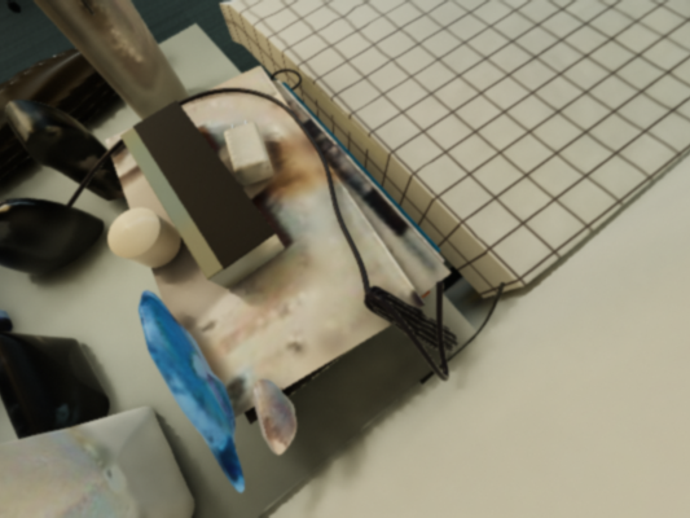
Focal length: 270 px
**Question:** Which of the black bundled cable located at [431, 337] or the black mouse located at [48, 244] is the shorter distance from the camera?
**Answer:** The black bundled cable is nearer.

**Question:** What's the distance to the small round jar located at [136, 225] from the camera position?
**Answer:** It's roughly 19.0 cm from the lens.

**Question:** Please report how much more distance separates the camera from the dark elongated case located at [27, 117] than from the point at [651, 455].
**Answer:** 13.0 cm farther.

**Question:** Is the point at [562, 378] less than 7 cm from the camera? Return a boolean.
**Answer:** false

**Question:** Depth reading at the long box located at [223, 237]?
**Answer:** Somewhere near 19.1 cm.

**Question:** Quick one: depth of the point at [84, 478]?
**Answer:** 15.1 cm or so.

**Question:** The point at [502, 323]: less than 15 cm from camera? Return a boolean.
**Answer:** false

